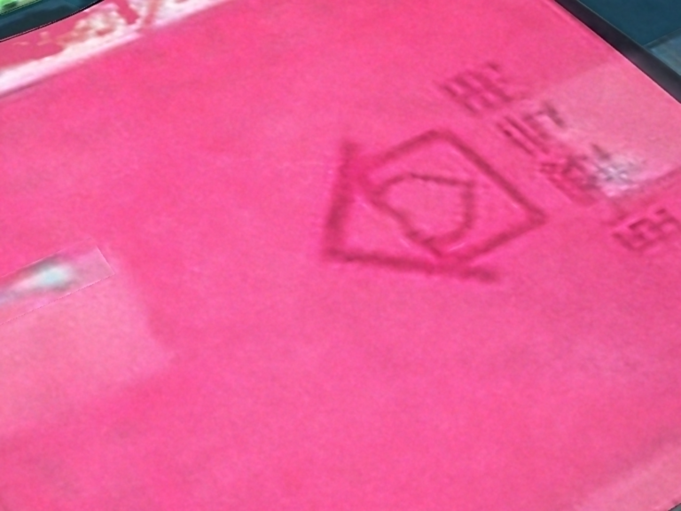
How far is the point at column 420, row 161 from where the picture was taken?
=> 769 millimetres
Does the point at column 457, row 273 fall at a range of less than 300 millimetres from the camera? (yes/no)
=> no
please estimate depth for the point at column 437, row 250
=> 739 millimetres
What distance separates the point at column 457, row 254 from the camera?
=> 739 millimetres
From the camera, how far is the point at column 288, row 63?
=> 799 millimetres
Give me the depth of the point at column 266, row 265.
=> 727 millimetres
